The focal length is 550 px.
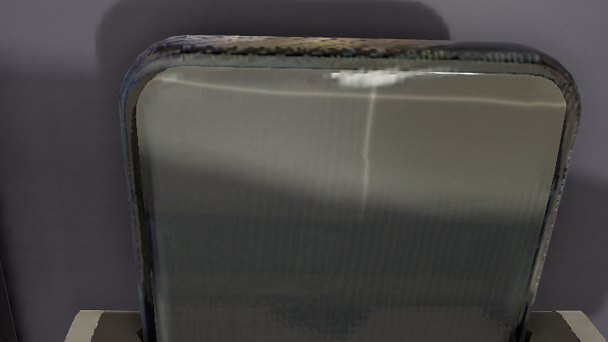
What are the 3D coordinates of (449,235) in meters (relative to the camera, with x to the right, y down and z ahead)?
(0.024, 0.011, 0.095)

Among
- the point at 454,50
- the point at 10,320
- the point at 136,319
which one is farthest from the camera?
the point at 10,320

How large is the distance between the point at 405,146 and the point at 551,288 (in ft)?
0.282

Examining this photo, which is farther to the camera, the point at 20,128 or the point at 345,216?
the point at 20,128

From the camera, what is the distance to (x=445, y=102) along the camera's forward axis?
84 mm

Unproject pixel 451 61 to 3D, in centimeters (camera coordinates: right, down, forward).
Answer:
(2.1, -1.6, 8.2)

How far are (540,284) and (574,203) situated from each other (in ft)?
0.080

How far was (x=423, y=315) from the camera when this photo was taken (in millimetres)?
103

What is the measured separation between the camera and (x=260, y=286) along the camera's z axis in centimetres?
9.8

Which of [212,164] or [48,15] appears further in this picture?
[48,15]

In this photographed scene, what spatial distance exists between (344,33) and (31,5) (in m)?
0.065

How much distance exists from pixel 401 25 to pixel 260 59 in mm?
47

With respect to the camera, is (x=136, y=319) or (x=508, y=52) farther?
(x=136, y=319)

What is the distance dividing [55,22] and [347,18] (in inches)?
2.39

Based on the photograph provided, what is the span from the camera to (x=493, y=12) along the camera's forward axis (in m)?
0.115

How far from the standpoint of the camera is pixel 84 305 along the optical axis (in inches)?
5.60

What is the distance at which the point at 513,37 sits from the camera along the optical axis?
118mm

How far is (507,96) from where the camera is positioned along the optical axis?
8.4 cm

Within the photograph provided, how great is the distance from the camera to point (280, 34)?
114mm

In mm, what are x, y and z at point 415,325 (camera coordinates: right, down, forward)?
(20, 28, 104)

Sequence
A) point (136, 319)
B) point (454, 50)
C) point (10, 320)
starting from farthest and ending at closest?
point (10, 320), point (136, 319), point (454, 50)

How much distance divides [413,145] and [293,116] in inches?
0.77

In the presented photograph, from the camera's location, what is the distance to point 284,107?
0.271ft
